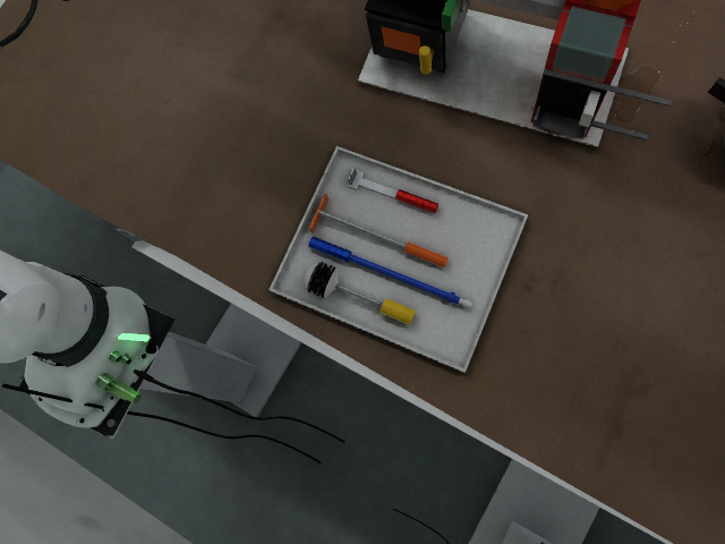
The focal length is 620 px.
The actual distance between the rake at [411, 247] and the brush at [323, 274] is close to 126 mm.
The range from the camera to the long blue rod at [339, 251] is 864 mm.
Relative to the camera, the brush at [323, 274] sits at a depth of 845 mm.
